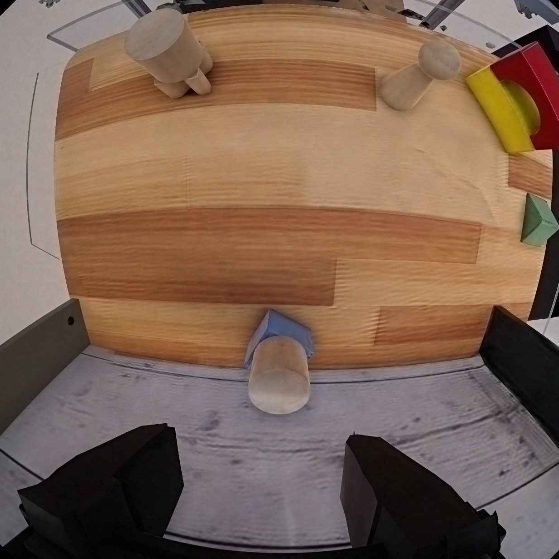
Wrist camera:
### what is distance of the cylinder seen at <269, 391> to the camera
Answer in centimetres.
~11.2 cm

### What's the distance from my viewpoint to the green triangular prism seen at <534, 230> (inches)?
~5.1 in

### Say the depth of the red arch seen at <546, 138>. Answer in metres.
~0.083 m

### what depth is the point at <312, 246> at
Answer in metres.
~0.152 m

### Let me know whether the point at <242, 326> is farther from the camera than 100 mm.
Yep

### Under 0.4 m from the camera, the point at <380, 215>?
Yep

